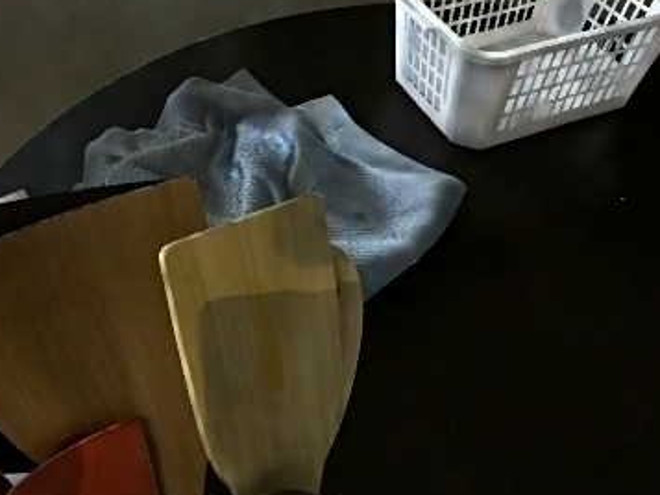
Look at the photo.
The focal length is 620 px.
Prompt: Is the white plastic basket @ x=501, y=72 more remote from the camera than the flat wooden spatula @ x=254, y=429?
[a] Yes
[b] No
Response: a

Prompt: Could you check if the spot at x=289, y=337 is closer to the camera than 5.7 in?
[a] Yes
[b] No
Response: b

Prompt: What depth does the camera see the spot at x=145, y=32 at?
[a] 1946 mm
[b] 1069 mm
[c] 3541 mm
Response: b

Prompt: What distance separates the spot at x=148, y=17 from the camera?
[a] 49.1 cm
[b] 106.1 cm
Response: b

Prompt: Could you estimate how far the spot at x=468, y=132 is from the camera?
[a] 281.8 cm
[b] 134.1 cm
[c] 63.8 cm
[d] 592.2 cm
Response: c

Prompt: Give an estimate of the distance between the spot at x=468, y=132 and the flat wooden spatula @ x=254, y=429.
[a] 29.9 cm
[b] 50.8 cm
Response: b

